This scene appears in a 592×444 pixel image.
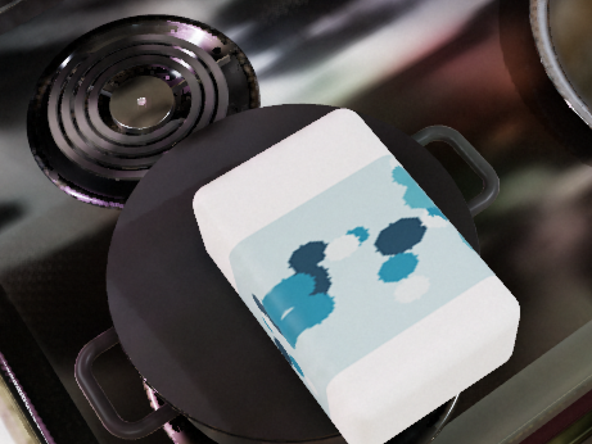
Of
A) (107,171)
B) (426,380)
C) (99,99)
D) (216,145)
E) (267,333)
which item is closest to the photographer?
(426,380)

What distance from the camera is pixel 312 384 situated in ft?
1.983

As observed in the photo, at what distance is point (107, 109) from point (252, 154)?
0.773 feet

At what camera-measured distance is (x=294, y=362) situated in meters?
0.615

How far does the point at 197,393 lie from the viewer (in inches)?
24.98

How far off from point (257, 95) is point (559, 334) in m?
0.290

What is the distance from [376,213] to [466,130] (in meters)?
0.253

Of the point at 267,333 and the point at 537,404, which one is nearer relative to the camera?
the point at 267,333

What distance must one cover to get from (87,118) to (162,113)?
0.074 meters

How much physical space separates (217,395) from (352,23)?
0.376 meters

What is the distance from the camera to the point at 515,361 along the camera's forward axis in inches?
29.46

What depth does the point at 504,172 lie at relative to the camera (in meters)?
0.818

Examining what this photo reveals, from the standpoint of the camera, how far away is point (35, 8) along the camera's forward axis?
0.922 m

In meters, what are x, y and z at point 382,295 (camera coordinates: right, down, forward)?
(0.045, 0.038, 0.588)

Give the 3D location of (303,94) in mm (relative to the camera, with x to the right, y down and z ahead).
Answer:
(6, -98, 864)

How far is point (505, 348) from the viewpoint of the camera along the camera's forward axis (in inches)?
23.96

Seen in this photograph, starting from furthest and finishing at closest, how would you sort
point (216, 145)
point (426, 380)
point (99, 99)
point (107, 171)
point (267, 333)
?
point (99, 99), point (107, 171), point (216, 145), point (267, 333), point (426, 380)

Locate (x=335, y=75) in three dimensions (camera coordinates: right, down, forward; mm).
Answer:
(31, -114, 871)

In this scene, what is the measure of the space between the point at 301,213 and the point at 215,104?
300mm

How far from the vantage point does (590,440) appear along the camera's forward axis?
0.770 m

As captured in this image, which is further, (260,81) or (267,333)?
(260,81)

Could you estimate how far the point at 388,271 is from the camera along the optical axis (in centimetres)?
59.3

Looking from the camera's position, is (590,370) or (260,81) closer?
(590,370)
